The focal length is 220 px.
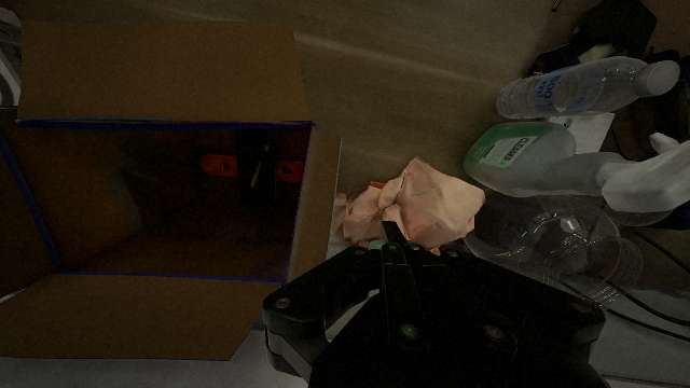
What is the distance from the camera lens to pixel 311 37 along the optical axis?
36.6cm

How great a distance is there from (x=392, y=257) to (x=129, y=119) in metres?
0.229

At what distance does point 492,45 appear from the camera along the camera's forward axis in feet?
1.236

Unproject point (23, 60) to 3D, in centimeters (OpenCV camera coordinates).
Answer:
(-26.2, -10.8, 18.2)

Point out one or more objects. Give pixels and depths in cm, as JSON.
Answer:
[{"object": "spray bottle", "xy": [501, 147], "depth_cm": 34.7}, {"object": "water bottle", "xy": [615, 83], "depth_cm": 23.5}]

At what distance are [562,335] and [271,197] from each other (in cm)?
40.0

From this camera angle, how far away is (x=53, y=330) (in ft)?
0.515

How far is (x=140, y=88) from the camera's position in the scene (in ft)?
0.607

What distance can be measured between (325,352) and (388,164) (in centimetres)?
38.8

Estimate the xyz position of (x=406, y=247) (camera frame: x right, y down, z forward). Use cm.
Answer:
(3.4, 2.9, 12.2)

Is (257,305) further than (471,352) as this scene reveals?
Yes

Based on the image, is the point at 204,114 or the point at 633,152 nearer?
the point at 204,114

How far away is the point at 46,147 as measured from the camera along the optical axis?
21.4cm

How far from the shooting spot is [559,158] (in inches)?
10.97

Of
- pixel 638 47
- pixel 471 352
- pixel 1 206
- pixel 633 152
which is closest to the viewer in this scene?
pixel 471 352

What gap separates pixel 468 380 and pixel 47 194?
1.187 ft

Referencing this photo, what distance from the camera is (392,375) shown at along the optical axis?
2.37 inches

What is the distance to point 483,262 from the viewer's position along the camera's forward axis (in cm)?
11.0
